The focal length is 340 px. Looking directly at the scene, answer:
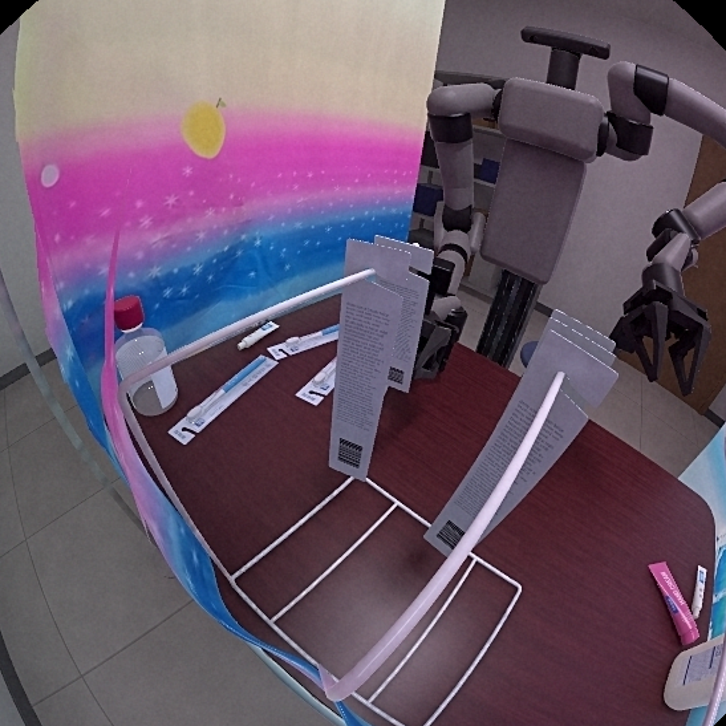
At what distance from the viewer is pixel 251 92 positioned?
0.385m

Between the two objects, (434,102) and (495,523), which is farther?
(434,102)

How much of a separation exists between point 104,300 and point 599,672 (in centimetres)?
80.2

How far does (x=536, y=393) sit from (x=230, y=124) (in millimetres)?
505

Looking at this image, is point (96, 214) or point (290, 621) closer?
point (290, 621)

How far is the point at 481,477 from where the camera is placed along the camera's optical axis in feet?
0.679

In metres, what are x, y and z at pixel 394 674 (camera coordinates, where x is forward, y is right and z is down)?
(0.230, 0.033, 0.298)

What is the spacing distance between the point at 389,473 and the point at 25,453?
1.761m

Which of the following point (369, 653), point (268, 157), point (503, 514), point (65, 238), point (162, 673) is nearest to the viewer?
point (369, 653)

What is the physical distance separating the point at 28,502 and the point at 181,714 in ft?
3.464

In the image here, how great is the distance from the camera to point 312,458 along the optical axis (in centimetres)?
44.0

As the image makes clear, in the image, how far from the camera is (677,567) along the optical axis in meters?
0.307

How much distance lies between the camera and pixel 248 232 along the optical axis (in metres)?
0.550

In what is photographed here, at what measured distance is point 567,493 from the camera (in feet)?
1.400

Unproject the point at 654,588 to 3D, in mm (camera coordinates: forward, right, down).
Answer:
(287, 429, 316)

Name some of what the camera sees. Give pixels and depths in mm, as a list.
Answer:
- pink tube (657, 570): 305 mm
- white wire rack (349, 682): 48 mm

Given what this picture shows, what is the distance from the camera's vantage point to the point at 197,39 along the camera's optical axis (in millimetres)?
262

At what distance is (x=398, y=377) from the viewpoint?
0.376 meters
